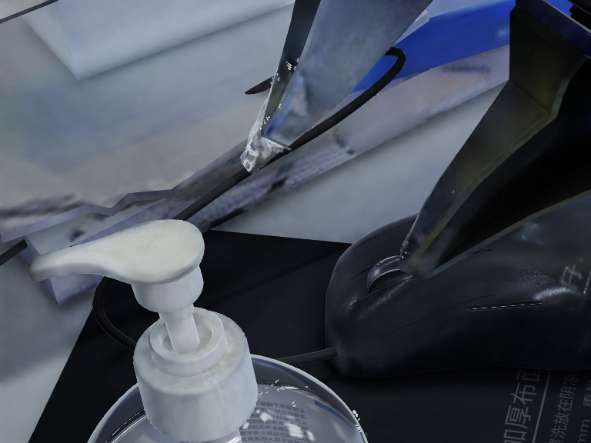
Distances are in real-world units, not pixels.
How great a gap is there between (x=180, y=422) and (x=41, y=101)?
24.0 centimetres

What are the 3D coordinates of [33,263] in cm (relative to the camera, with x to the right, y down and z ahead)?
(-6.5, 1.0, 46.7)

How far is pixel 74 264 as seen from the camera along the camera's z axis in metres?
0.462

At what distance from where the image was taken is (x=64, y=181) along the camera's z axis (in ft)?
2.157

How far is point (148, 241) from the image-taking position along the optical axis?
462 mm

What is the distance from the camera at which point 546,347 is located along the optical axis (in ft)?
2.030

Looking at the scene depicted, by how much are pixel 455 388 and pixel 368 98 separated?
4.19 inches

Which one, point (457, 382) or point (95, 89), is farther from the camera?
point (95, 89)

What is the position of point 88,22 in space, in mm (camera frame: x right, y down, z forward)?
(-76, -73, 686)

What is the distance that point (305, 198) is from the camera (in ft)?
2.347

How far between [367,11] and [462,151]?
0.072 m

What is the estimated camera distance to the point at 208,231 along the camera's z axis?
2.316 ft

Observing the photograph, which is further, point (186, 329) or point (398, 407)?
point (398, 407)

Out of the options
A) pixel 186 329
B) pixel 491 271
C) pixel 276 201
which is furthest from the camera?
pixel 276 201

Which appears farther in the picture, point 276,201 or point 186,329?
point 276,201

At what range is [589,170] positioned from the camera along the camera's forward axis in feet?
1.493

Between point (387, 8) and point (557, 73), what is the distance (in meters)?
0.100

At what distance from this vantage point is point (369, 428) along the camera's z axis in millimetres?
624

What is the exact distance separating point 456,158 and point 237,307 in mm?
241

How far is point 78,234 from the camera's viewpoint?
0.678m

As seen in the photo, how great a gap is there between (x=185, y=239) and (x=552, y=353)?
0.199 meters

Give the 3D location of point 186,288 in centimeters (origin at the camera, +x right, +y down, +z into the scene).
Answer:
(-2.7, 1.6, 46.1)

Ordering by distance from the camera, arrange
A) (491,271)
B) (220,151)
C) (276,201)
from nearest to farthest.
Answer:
(491,271)
(220,151)
(276,201)
